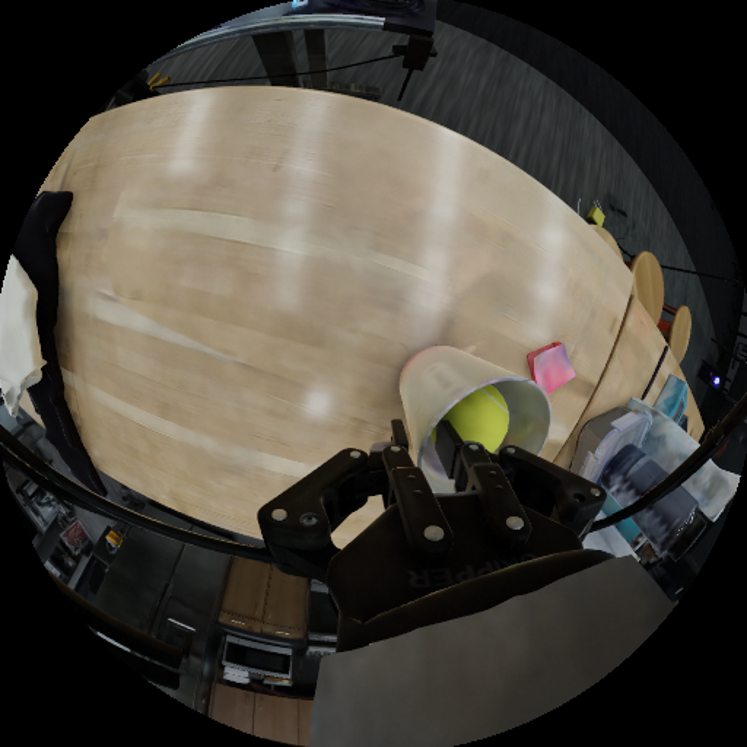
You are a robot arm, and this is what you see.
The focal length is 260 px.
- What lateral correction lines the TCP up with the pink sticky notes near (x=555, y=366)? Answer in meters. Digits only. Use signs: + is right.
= +0.193
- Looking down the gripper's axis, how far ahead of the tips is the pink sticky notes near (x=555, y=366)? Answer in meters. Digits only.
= 0.113
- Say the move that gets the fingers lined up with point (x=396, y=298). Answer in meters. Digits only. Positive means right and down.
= [-0.009, -0.089]
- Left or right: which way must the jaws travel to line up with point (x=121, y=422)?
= left
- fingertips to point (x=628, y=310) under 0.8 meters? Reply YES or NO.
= YES.
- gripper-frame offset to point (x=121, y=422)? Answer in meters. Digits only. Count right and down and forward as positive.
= [-0.388, +0.049, +0.075]
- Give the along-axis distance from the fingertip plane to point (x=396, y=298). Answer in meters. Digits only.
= 0.089
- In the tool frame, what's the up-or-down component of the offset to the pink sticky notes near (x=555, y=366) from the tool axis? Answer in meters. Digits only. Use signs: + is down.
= -0.022
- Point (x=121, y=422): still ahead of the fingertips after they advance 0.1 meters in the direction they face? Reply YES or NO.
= NO.
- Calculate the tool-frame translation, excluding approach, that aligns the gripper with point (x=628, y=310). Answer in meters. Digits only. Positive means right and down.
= [+0.363, -0.111]
